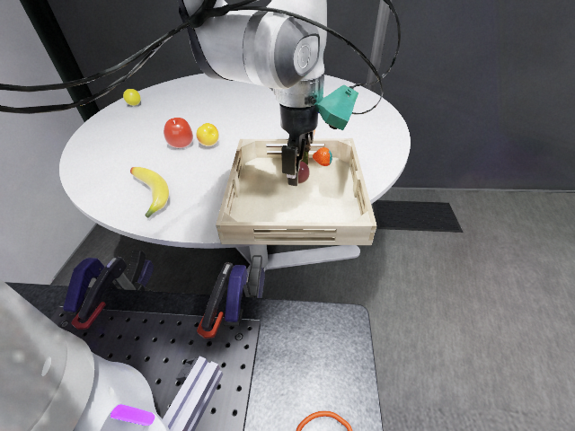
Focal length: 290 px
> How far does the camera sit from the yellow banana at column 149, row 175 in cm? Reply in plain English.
Approximately 65.7cm.
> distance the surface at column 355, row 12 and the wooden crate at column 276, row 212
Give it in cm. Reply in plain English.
roughly 107.8cm
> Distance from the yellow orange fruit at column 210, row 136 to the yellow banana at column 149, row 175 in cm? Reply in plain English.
My estimate is 20.0cm.
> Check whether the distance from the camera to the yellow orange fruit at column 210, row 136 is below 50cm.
no
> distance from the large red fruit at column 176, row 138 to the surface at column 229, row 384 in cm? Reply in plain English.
About 62.1cm.
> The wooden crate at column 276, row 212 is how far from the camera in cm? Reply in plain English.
About 61.0cm from the camera.
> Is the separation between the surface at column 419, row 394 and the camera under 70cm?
no
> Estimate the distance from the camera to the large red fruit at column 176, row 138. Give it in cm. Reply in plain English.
Looks like 77.4cm.
